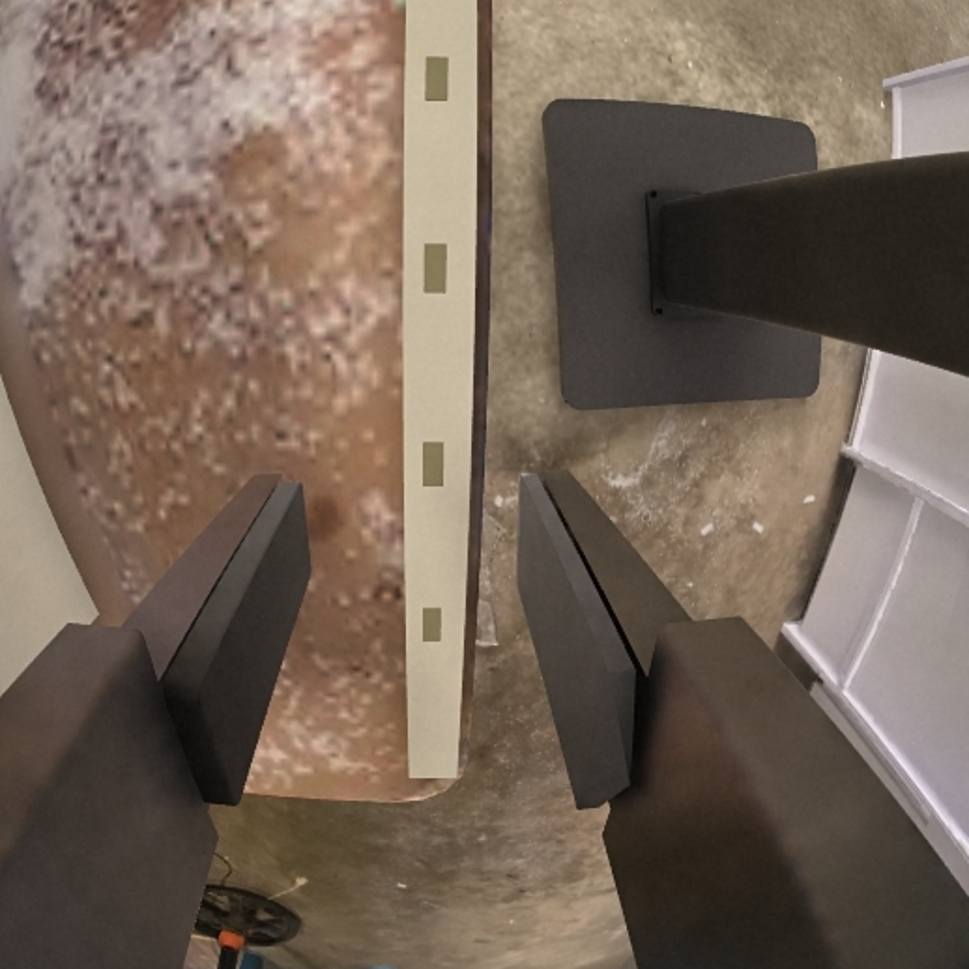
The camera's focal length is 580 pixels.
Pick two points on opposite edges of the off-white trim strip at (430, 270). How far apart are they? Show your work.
Real size ≈ 1.3 cm
Edges: (404, 270), (474, 271)
Size in the image = √((474 - 404)² + (271 - 270)²) = 70 px
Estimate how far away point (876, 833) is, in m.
0.018
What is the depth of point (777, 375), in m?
0.856
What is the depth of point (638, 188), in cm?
75.5
